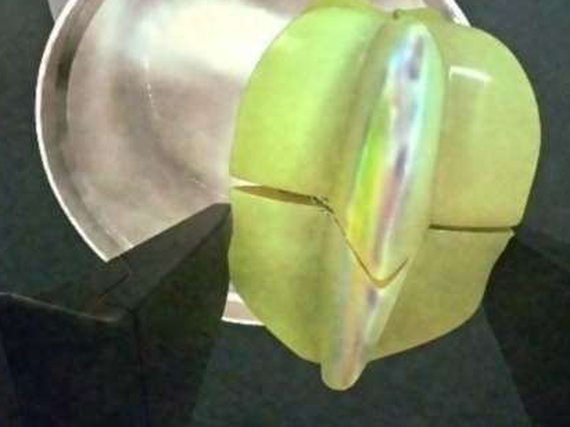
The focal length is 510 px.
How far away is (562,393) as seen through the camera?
0.078 m

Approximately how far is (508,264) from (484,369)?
0.615 feet

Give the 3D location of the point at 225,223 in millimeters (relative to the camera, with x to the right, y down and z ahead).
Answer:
(-11, 2, 98)

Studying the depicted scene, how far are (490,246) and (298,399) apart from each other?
20.5cm

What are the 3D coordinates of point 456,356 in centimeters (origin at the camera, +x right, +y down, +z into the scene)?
(8.4, 6.9, 25.2)

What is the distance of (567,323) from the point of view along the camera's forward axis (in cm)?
7.6

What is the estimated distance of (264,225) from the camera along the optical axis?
9.6 cm

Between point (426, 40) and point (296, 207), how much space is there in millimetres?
37

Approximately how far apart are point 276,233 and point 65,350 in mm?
52

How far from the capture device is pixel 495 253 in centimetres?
9.3

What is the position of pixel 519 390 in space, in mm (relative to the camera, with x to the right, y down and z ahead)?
(41, 30, 90)

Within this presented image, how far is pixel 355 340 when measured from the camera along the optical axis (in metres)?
0.084

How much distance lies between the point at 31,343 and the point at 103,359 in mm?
14

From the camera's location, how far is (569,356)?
0.076 m

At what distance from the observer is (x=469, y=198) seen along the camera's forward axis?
0.280 feet

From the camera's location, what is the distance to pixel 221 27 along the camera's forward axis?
0.547 ft

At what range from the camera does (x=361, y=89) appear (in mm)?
78
